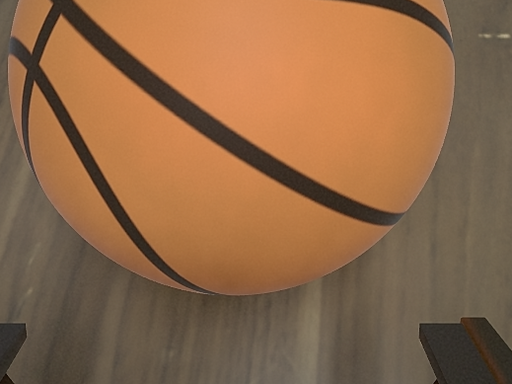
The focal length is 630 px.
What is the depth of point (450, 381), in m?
0.095
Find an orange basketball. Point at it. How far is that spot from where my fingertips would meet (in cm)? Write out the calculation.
Where the fingertips would meet: at (226, 346), depth ≈ 12.3 cm
Orange basketball: at (194, 136), depth ≈ 11.9 cm
Forward = object depth - fingertip depth = 11.9 - 12.3 = -0.4 cm
Right of the fingertips ≈ -0.6 cm
Down from the fingertips ≈ -4.1 cm
Total distance = sqrt(forward^2 + right^2 + down^2) = sqrt((-0.4)^2 + (-0.6)^2 + (-4.1)^2) = 4.2 cm
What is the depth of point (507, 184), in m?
0.225
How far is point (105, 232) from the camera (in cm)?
14.0
